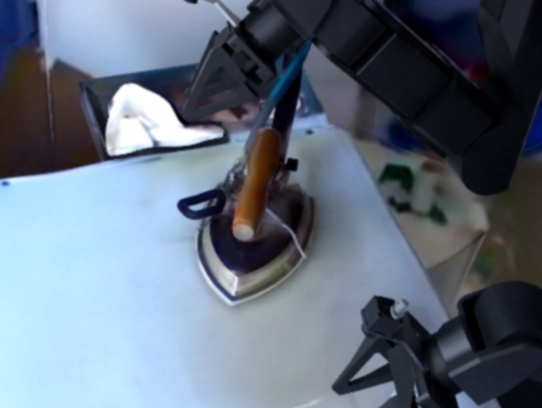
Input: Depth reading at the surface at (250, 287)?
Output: about 129 cm
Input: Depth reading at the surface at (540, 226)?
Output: about 252 cm
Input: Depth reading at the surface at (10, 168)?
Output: about 200 cm
